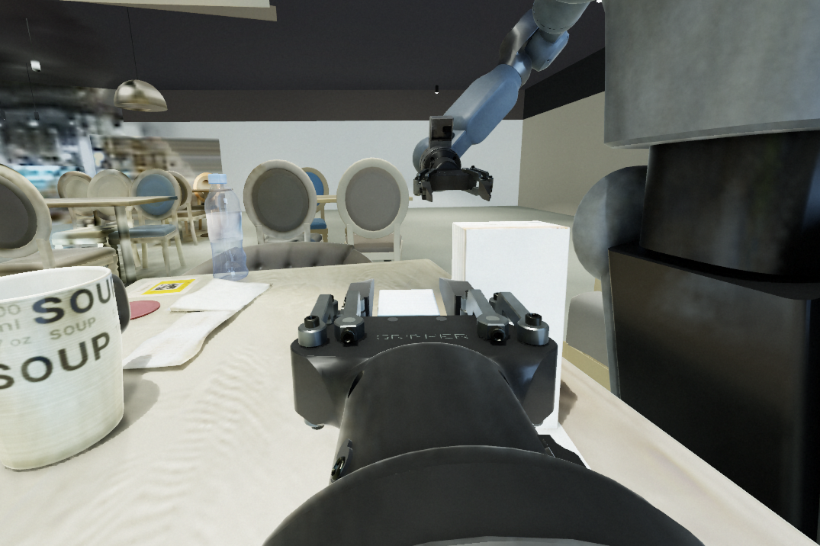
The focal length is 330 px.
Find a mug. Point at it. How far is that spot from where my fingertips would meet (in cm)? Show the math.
Where the fingertips would meet: at (406, 282), depth ≈ 23.3 cm
Mug: at (43, 372), depth ≈ 22.8 cm
Ahead = object depth - fingertip depth = 22.8 - 23.3 = -0.5 cm
Right of the fingertips ≈ -24.9 cm
Down from the fingertips ≈ 6.1 cm
Distance = sqrt(ahead^2 + right^2 + down^2) = sqrt((-0.5)^2 + (-24.9)^2 + 6.1^2) = 25.6 cm
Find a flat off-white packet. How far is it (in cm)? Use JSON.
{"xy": [174, 347], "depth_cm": 39.5}
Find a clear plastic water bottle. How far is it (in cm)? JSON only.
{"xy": [223, 227], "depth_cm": 64.7}
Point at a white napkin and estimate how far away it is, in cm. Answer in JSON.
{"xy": [196, 301], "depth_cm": 54.2}
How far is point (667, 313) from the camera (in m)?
0.295
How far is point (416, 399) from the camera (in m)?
0.067
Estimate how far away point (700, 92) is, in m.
0.223
